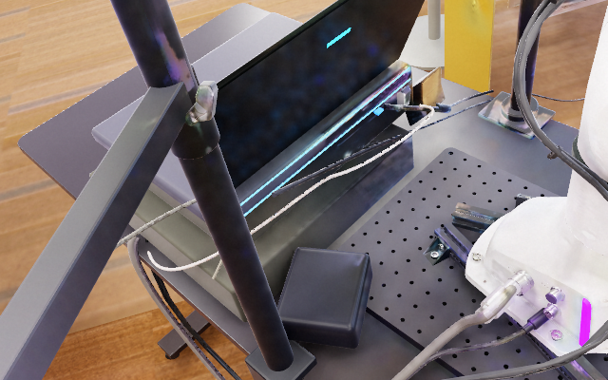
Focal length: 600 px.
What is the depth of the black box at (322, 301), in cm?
75.3
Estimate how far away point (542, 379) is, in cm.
65.6
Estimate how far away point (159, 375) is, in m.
1.63
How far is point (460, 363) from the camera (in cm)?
68.5
